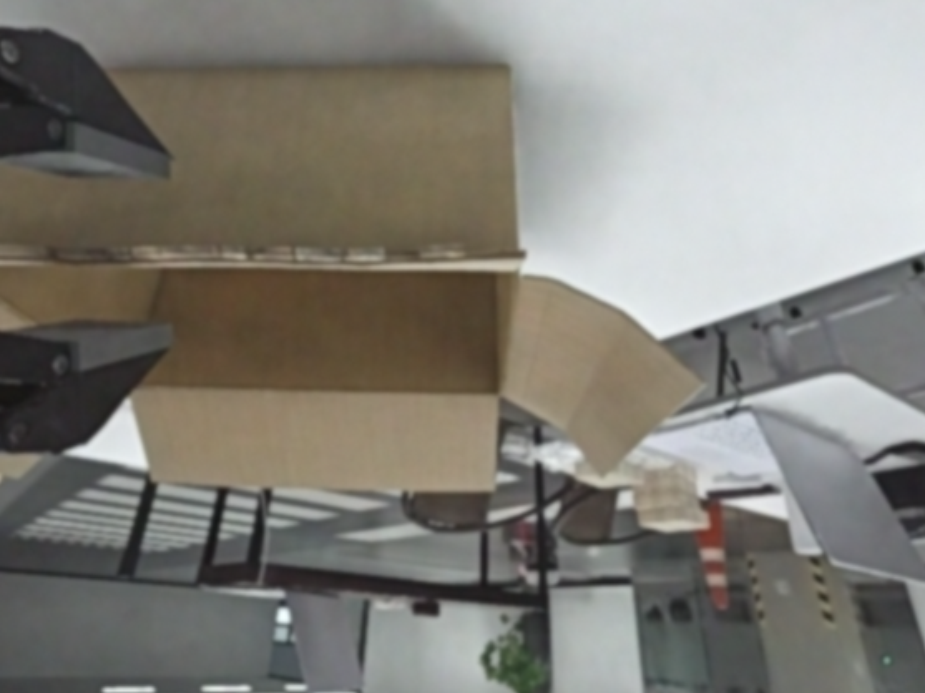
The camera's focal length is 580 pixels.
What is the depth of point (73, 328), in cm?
13.8
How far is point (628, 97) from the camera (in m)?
0.266
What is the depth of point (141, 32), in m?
0.246
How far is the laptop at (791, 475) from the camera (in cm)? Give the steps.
True span ≈ 42.1 cm
Endpoints: (701, 418), (921, 558)
Span in the image = √((921 − 701)² + (558 − 418)²) = 261 px
Depth = focal length × true span ÷ span in the image = 580 × 42.1 ÷ 261 = 93.6 cm
